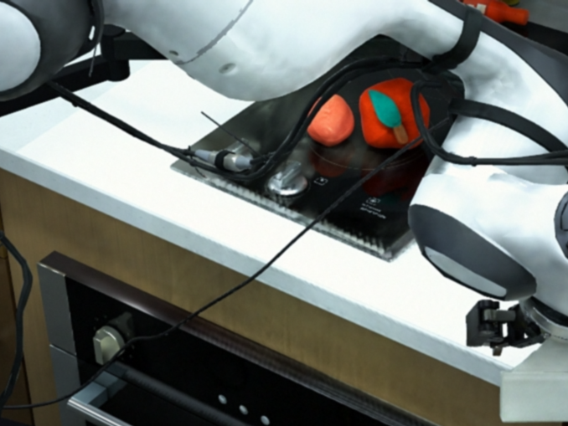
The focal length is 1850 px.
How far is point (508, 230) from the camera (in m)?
1.31
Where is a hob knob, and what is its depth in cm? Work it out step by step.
Location: (291, 182)
Edge pixels: (281, 170), (297, 193)
Size in the image = sqrt((297 - 281)**2 + (193 - 170)**2) = 28 px
Physical size ~ 3.0 cm
Depth = focal length * physical size / size in the image = 1850 * 3.0 / 28 = 198.2 cm
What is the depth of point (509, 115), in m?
1.34
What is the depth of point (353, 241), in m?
1.91
